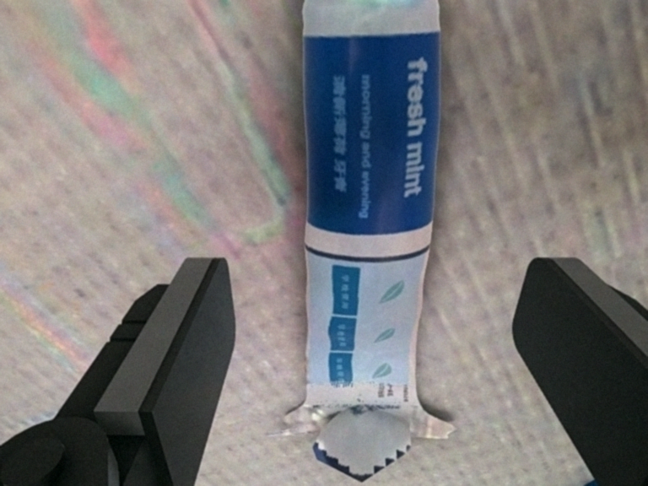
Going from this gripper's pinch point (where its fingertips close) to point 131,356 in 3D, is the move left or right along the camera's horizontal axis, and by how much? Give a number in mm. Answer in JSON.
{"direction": "left", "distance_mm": 36}

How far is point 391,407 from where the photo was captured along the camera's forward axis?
0.18 meters

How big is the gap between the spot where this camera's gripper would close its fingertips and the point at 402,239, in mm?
44

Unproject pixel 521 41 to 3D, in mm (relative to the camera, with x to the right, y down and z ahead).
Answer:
(56, -57, 116)

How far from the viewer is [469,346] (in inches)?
6.70

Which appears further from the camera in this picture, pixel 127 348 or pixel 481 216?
pixel 481 216

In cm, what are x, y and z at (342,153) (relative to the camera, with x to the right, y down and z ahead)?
(0.5, -2.3, 10.5)

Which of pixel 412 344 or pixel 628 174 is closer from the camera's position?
pixel 628 174

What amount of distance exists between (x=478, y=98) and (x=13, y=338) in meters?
0.20

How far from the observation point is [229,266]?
0.505 feet

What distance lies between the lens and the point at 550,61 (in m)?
0.12

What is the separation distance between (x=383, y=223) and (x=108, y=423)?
86 mm

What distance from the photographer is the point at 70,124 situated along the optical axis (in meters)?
0.13

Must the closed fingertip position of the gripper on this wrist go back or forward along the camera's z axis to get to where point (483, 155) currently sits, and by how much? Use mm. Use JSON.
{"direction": "forward", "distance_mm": 50}

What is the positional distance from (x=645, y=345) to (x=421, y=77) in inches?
2.74

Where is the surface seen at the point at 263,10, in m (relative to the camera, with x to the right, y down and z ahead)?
(-0.017, -0.064, 0.114)

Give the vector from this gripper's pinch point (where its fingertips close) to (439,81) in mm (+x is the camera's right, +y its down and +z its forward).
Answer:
(18, -52, 21)

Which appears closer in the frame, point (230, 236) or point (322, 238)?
point (322, 238)

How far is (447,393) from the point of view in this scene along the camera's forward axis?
18.4 centimetres

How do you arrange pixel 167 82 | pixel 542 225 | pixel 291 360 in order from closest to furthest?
pixel 167 82 → pixel 542 225 → pixel 291 360

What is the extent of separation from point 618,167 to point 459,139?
5.3 centimetres

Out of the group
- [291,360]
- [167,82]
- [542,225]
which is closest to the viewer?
[167,82]

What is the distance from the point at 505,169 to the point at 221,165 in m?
0.09

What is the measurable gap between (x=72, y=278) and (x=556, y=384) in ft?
0.53

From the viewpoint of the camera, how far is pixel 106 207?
14.3cm

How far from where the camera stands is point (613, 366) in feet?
0.19

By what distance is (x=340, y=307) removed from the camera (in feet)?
0.47
